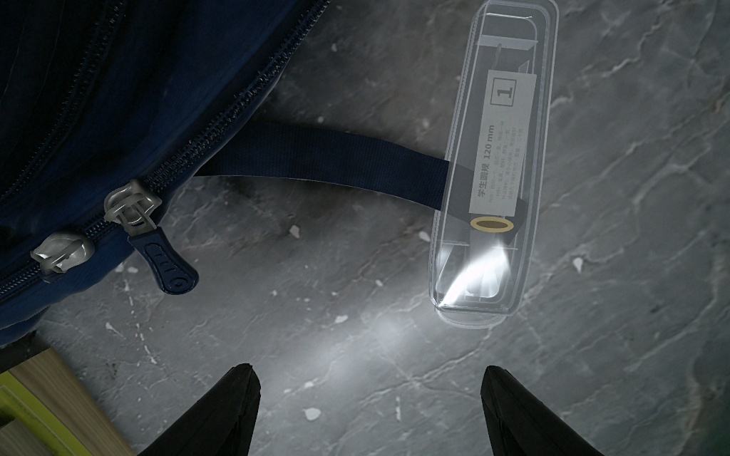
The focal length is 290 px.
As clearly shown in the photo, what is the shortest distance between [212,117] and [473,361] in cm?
16.0

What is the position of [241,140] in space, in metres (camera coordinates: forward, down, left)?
(0.113, -0.034, 0.048)

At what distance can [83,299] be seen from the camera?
0.466 feet

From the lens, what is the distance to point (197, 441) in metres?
0.060

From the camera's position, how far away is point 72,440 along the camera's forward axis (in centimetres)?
13.6

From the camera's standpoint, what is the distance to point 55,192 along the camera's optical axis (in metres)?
0.090

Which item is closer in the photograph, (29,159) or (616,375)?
(29,159)

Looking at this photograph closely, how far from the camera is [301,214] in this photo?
139 millimetres

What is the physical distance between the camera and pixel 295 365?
15.0cm

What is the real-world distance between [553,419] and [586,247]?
0.109 m

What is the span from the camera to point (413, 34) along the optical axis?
0.128 meters

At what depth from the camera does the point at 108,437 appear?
148mm

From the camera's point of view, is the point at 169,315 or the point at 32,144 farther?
the point at 169,315

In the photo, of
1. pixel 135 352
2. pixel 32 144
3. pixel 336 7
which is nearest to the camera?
pixel 32 144

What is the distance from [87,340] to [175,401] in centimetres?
5.3

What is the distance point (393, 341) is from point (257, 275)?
77 mm

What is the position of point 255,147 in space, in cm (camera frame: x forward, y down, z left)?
(11.4, -3.2, 4.3)
